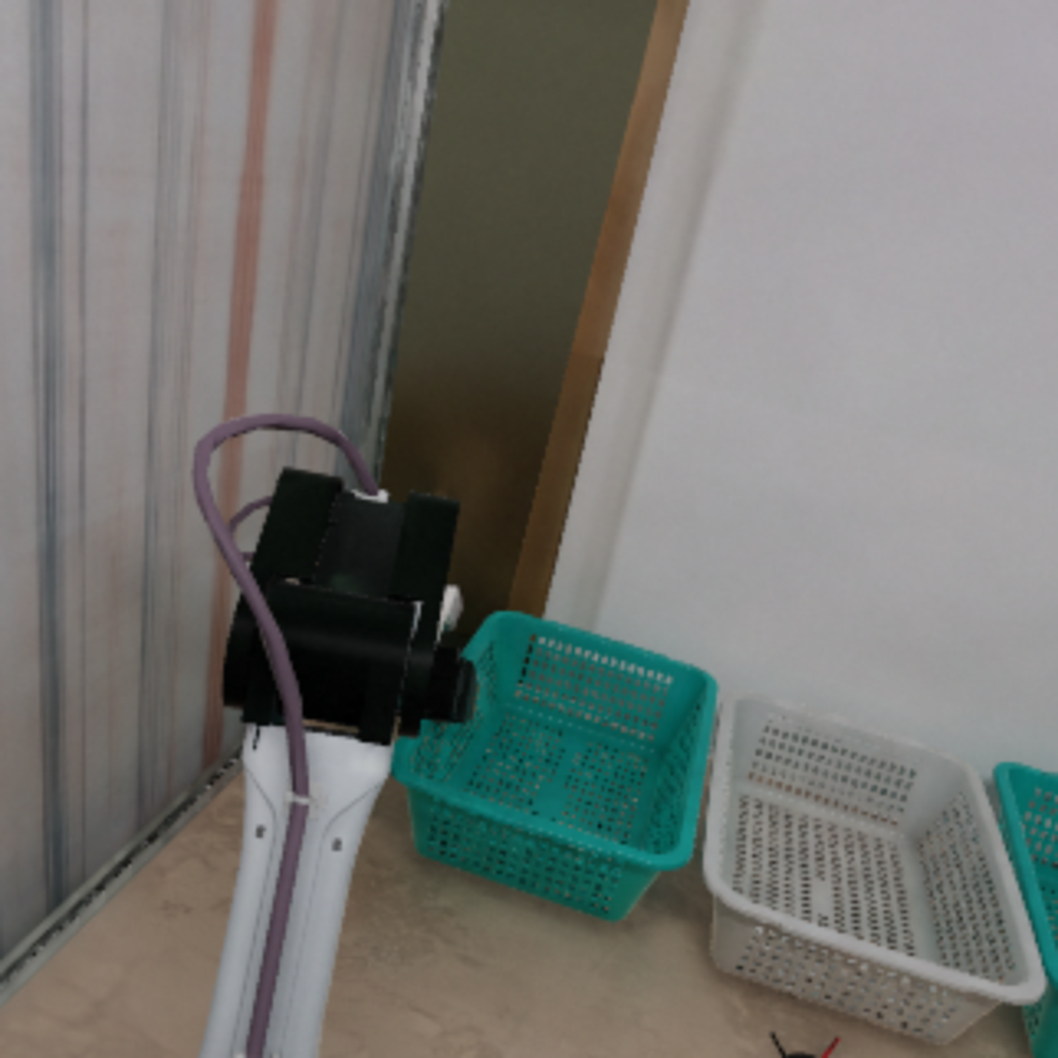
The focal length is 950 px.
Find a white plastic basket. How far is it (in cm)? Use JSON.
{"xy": [934, 800], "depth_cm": 99.0}
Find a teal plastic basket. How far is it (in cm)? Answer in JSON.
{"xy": [688, 688], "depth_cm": 104.6}
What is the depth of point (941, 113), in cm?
89.2
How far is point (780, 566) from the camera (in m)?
1.094
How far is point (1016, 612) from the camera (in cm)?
103.6
